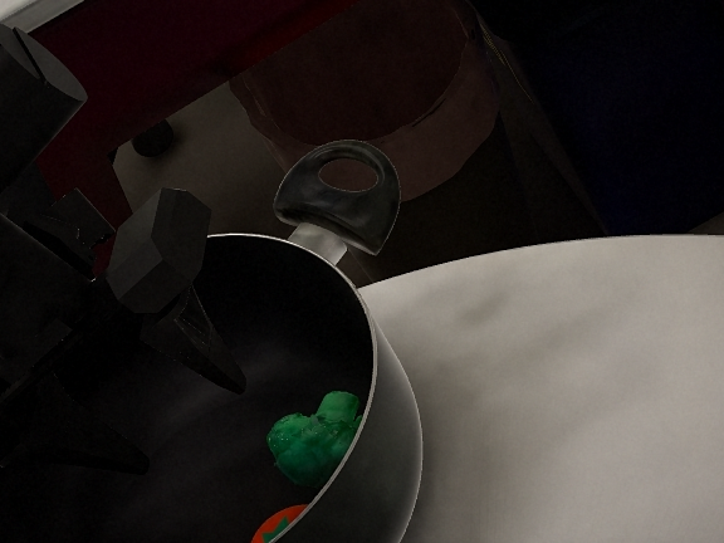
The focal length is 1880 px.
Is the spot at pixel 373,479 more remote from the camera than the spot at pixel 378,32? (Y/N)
N.
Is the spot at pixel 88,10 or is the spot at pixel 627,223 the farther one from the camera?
The spot at pixel 627,223.
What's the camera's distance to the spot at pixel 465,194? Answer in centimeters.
194cm.
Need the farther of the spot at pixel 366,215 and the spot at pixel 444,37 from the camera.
The spot at pixel 444,37.
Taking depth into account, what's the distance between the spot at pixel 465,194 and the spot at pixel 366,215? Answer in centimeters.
91cm.
